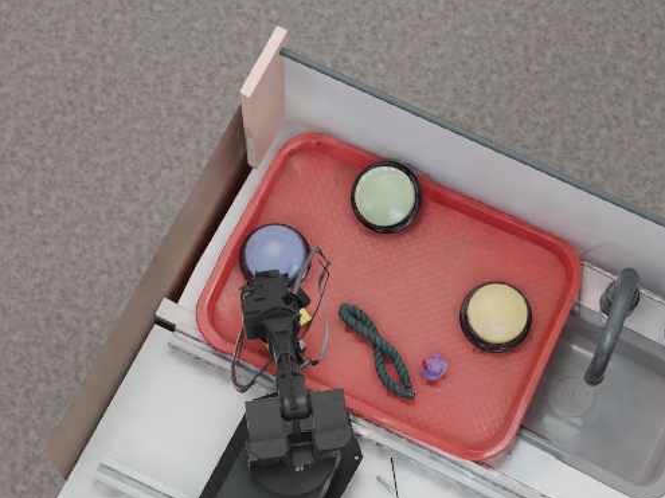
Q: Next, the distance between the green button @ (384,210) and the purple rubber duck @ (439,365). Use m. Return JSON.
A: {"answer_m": 0.20}
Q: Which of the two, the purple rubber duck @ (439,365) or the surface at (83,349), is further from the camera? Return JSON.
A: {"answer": "surface at (83,349)"}
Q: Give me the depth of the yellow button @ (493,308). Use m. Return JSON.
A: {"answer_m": 2.41}
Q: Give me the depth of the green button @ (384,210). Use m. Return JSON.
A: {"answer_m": 2.44}
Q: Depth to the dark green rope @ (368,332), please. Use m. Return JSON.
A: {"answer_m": 2.42}
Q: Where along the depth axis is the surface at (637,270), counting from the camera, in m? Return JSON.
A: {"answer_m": 2.44}
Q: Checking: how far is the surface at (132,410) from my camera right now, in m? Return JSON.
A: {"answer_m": 2.44}
